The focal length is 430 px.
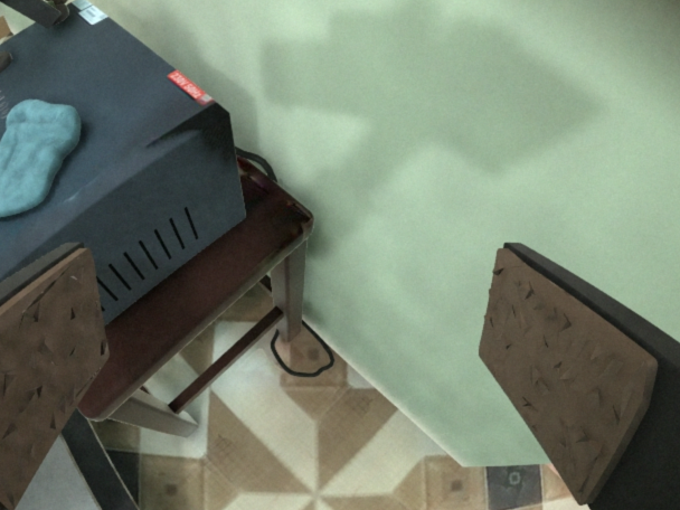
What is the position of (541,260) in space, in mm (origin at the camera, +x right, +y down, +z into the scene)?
(37, 1, 73)

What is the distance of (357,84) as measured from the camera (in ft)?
1.032

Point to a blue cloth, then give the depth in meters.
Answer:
[31, 158], 0.270 meters

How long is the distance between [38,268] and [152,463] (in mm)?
840

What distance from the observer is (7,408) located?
43 mm

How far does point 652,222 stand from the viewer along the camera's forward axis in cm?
20.7

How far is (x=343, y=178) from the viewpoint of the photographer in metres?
0.420

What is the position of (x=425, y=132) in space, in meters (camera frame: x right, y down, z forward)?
(0.063, -0.089, 0.301)

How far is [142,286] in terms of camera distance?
1.307ft

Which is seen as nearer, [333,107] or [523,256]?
[523,256]

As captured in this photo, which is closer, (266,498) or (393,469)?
(266,498)

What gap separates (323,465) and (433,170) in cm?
65.2

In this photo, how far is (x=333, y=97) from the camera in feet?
1.131

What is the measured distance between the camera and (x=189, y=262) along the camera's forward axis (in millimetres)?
443

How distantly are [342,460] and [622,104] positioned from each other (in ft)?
2.527

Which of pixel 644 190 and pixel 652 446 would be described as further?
pixel 644 190

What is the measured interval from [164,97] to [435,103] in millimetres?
219

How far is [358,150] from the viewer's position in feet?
1.222
